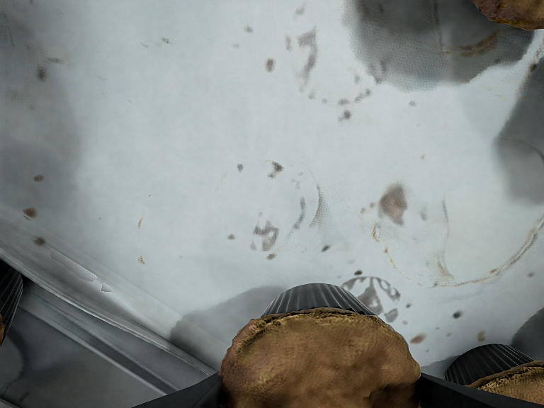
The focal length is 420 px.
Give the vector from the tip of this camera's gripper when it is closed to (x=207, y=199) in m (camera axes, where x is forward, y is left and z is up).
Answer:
(0.036, 0.051, 0.079)

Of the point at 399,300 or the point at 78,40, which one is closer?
the point at 78,40

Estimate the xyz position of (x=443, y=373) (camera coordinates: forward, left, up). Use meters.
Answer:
(0.255, -0.104, -0.103)

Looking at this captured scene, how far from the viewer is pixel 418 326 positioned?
242 millimetres

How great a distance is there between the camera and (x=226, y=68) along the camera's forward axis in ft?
0.622

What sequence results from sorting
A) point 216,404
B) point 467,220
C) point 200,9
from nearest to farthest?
point 216,404 < point 200,9 < point 467,220

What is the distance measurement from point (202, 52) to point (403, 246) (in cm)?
14.0

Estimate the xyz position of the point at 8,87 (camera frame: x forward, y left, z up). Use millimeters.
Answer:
(192, 120, 53)

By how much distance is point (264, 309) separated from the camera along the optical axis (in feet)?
0.778

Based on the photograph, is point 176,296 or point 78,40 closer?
point 78,40

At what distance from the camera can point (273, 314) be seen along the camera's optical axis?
156 mm

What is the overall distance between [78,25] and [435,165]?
177mm

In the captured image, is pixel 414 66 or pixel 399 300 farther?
pixel 399 300

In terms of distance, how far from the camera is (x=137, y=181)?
0.209 meters

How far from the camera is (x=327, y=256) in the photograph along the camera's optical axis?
0.738 feet

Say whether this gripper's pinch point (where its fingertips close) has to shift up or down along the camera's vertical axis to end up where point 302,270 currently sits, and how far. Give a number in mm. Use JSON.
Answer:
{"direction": "up", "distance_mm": 40}

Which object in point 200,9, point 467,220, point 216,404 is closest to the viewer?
point 216,404

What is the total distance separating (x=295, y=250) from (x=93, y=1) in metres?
0.149

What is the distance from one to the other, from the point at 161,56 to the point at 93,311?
0.435ft

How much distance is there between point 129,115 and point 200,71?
0.040 metres

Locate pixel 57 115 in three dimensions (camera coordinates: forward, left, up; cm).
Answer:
(19.7, 10.1, 4.2)

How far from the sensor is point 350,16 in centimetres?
18.2

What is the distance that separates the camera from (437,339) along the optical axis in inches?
9.67

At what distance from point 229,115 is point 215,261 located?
78 mm

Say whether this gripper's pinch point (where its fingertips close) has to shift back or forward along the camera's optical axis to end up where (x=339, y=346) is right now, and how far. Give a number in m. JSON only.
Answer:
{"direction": "back", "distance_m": 0.031}

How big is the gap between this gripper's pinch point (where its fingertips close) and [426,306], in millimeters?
93

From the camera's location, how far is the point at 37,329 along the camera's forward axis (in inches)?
9.62
